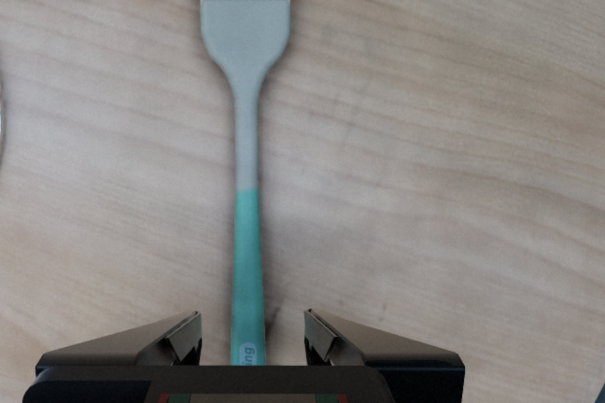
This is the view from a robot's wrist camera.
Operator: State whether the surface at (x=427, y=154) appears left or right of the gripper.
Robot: Right
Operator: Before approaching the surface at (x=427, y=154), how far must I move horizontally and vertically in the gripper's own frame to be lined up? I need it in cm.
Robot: Right: 7 centimeters; up: 6 centimeters
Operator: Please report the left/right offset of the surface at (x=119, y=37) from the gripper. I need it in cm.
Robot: Left: 5 centimeters
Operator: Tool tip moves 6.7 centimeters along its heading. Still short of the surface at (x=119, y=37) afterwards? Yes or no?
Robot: No
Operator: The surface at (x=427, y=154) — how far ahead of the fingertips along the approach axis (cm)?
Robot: Approx. 3 centimeters
